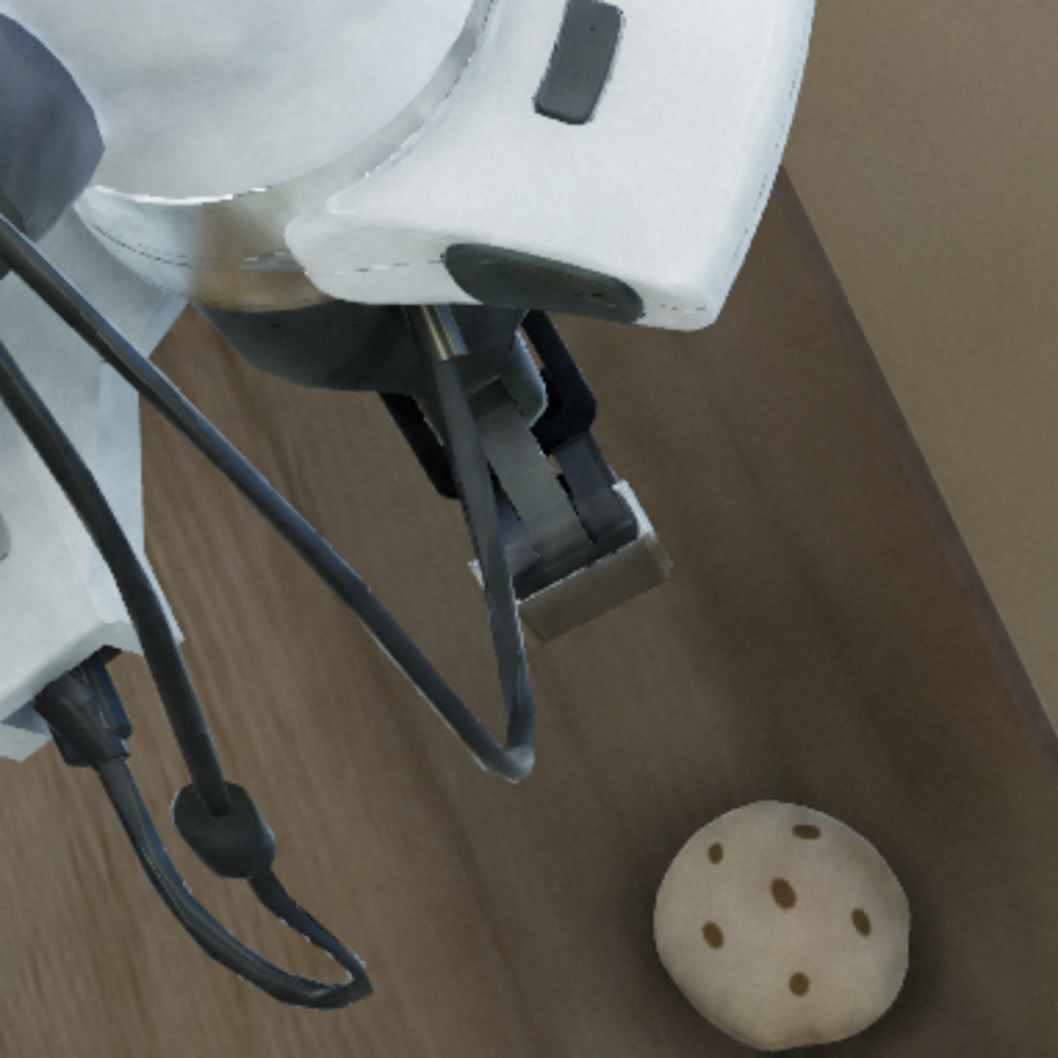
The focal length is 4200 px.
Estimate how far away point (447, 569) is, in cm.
95.7
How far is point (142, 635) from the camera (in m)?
0.596
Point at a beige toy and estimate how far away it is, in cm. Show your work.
Position in the image: (829, 915)
Edge pixels: (692, 836), (874, 1018)
Size in pixels = √((874 - 692)² + (1018 - 836)²) = 257 px
Physical size ≈ 5.4 cm
Depth = focal length · physical size / size in pixels = 4200 · 5.4 / 257 = 88.2 cm
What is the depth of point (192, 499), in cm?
97.1
